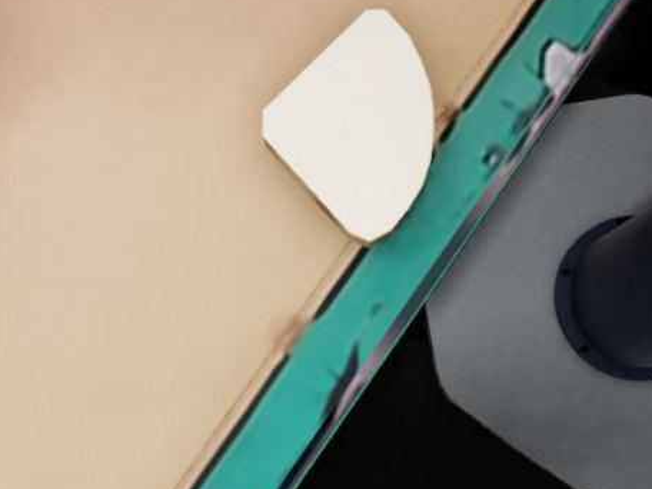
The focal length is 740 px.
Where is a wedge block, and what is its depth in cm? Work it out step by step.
Position in the image: (335, 140)
Endpoints: (306, 192), (427, 75)
Span in pixels = √((427 - 306)² + (192 - 75)²) = 168 px
Physical span ≈ 4.7 cm
Distance from the camera = focal length × physical span / span in pixels = 740 × 4.7 / 168 = 20.7 cm
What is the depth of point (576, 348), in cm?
92.4
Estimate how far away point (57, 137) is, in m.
0.208
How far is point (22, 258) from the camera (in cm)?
20.4
